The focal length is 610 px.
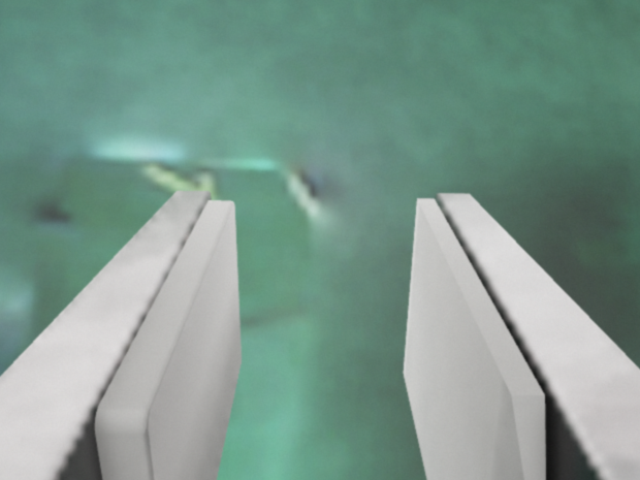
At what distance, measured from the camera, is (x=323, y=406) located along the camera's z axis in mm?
732

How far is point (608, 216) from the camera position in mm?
868

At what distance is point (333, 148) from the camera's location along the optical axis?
837mm

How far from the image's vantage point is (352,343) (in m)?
0.760

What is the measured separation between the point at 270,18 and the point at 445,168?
32.8 centimetres

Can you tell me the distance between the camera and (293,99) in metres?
0.850

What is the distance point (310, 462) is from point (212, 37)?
1.898ft

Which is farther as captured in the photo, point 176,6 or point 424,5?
point 424,5

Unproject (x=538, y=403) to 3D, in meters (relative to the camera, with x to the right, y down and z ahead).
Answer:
(0.013, 0.010, 0.036)

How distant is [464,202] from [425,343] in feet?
0.055

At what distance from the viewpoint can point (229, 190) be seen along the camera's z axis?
2.614 ft

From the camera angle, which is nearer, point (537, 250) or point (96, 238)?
point (96, 238)

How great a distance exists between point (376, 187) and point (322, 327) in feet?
0.674

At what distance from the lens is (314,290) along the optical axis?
2.537 ft

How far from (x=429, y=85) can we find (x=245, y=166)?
11.66 inches

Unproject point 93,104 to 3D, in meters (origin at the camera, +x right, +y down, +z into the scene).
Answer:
(-0.296, -0.176, 0.804)

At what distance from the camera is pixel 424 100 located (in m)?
0.880

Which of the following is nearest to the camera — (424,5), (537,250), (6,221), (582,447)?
(582,447)

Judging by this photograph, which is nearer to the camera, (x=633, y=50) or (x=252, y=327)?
(x=252, y=327)

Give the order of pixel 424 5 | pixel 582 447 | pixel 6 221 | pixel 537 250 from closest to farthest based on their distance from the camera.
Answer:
pixel 582 447 → pixel 6 221 → pixel 537 250 → pixel 424 5

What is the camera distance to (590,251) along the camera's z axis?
0.848 meters

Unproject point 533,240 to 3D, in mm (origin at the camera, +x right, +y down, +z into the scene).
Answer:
(290, 0, 840)

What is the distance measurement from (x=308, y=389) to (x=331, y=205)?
240 millimetres
